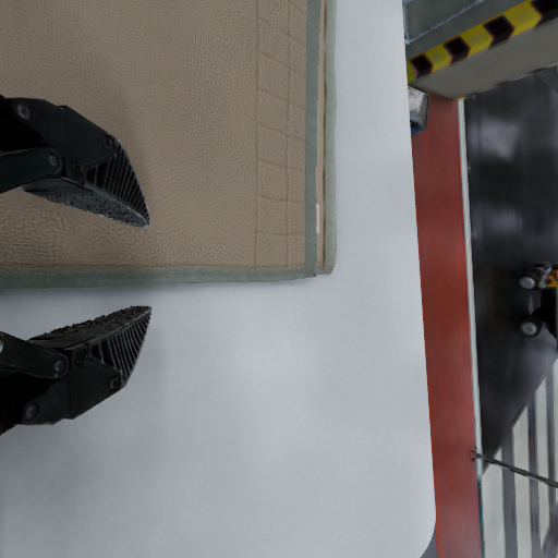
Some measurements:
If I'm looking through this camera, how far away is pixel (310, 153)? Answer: around 32.4 centimetres
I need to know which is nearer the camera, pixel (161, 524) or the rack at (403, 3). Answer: pixel (161, 524)
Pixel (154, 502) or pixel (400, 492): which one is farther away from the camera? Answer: pixel (400, 492)
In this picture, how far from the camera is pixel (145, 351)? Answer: around 23.4 centimetres
